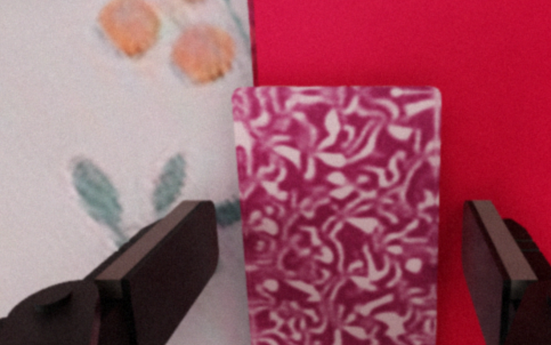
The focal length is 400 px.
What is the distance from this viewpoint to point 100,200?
0.160 m

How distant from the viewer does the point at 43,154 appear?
0.527 ft

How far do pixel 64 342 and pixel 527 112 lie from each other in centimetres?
10.8

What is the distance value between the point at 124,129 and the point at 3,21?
51 millimetres

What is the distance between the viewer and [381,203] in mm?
114

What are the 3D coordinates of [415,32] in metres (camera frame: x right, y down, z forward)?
(0.038, -0.037, 0.097)

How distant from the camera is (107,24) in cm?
14.2

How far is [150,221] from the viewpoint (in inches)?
6.21

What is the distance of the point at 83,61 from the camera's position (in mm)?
148

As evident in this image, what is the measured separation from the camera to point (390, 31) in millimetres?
99

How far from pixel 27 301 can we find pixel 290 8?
0.079m

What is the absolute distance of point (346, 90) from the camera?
10.4 centimetres

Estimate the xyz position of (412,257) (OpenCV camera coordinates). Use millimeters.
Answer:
(42, 24, 117)

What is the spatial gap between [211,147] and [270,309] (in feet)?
0.177

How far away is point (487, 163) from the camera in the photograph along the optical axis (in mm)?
104

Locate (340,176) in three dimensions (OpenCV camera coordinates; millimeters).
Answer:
(20, 1, 114)
